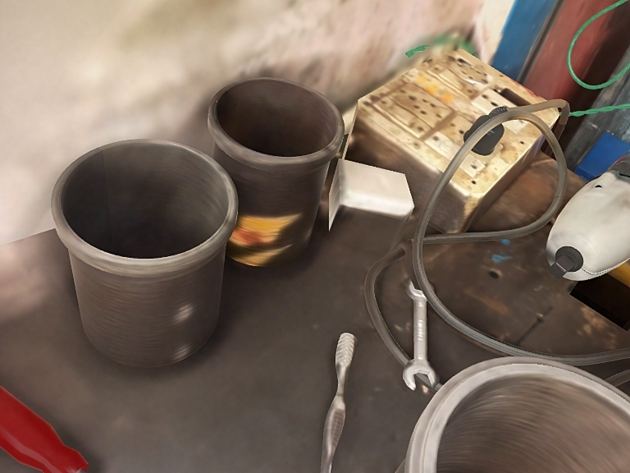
Given 0.35 metres, is the silver open end spanner near (422, 356) nearer the camera than that? Write 1 for yes and 0 for no.
0
Depth to pixel (434, 293), please.
Around 0.502 metres
How far away from the viewer does the sleeve near (151, 311) sit?
Around 0.377 metres
I'm trying to tell which is farther from the camera, pixel (572, 373) or the small white box near (373, 199).
The small white box near (373, 199)
Is the grey cord near (431, 297) nearer to the camera than pixel (51, 469), or the other way round?
Pixel (51, 469)
